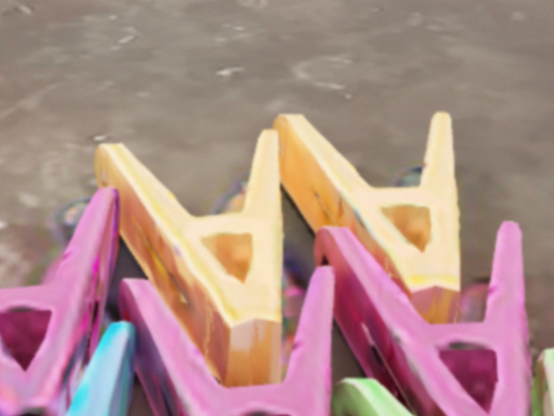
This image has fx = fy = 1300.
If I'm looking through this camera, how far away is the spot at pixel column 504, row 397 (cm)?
16.3

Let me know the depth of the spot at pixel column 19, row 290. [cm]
17.9

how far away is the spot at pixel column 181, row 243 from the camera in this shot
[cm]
18.9

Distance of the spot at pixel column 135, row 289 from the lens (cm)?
17.9

